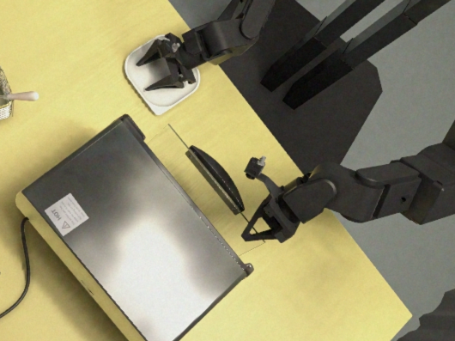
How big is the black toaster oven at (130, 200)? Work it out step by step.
True size ≈ 35.0 cm
Opposite edges: (83, 144), (217, 303)
Size in the image = sqrt((217 - 83)^2 + (303 - 144)^2) = 208 px
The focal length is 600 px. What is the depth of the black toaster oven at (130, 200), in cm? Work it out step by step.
Depth = focal length * true size / size in the image = 600 * 35.0 / 208 = 101.0 cm
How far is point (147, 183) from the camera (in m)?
1.01
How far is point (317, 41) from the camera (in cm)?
161.0
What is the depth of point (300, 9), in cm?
203.3
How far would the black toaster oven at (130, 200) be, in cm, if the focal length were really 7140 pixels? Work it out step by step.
Depth = focal length * true size / size in the image = 7140 * 35.0 / 208 = 1201.4 cm
